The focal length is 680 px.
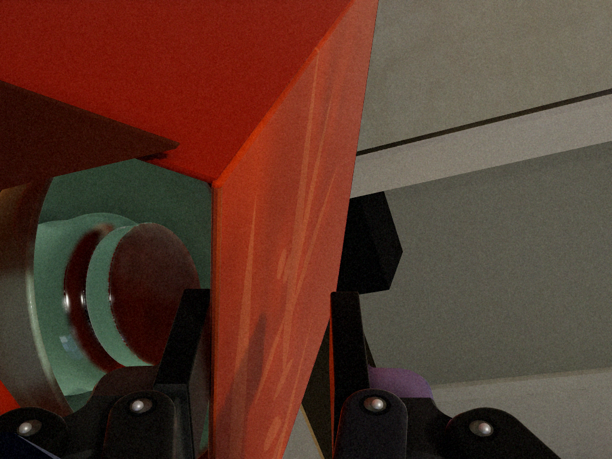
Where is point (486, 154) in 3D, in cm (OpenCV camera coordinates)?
(48.6, -20.2, 183.7)

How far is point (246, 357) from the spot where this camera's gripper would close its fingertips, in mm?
21

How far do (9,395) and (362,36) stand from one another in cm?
18.9

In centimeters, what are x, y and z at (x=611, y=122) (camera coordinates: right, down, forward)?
(76.9, -26.8, 171.2)

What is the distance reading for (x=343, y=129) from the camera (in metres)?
0.284

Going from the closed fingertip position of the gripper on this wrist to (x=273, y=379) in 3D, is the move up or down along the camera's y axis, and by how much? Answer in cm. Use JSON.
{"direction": "down", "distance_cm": 2.8}

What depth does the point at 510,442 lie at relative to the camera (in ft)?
0.373

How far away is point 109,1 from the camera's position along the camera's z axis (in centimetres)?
18.8

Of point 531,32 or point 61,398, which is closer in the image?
point 61,398

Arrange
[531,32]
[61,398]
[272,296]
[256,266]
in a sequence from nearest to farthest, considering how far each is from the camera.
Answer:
[256,266], [272,296], [61,398], [531,32]

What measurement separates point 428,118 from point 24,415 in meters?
1.793

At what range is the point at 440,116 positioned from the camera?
1.829 meters

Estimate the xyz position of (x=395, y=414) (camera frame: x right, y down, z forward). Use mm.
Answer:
(16, 33, 120)

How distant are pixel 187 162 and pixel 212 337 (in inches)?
1.63

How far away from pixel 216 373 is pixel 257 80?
2.81 inches

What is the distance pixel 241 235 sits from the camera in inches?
5.98

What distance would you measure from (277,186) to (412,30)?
167.9cm

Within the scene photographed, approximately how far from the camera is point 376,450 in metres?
0.112

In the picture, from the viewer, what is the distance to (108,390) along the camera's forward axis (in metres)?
0.134

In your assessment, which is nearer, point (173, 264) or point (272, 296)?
point (272, 296)

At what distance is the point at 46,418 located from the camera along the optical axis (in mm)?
120

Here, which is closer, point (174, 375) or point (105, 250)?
point (174, 375)

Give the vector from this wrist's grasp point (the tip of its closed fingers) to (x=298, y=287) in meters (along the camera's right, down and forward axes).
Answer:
(0.006, -0.004, 0.085)

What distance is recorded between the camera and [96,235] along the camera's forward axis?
29.4 cm

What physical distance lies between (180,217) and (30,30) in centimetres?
20.5

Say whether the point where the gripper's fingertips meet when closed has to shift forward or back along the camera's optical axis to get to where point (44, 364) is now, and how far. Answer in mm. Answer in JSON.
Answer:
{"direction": "forward", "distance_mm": 62}

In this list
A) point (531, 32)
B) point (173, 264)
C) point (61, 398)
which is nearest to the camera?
point (61, 398)
